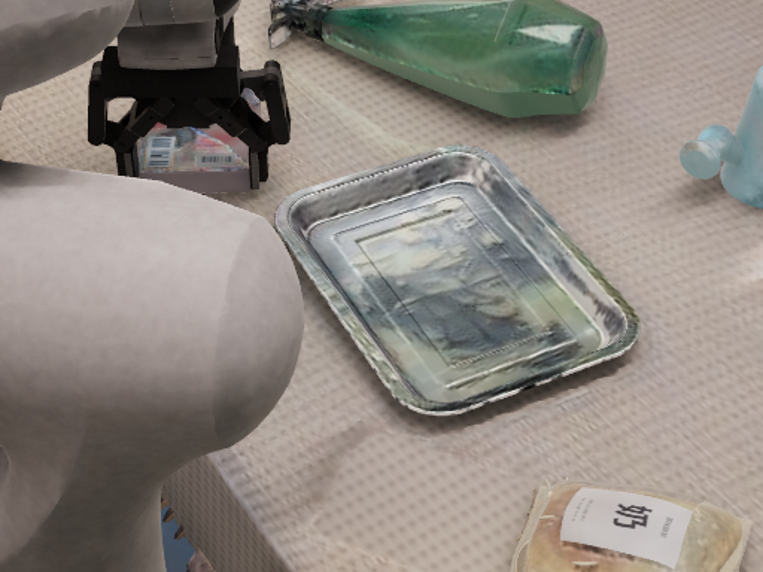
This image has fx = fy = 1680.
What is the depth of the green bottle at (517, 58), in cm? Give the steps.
Physical size ≈ 21.0 cm
Edge pixels: (359, 58), (606, 58)
Apparent size = 606 - 359 = 247 px
Distance = focal length · physical size / apparent size = 1680 · 21.0 / 247 = 142.8 cm
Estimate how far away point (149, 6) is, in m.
1.01
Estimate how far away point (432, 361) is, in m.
1.14
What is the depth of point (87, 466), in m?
0.66
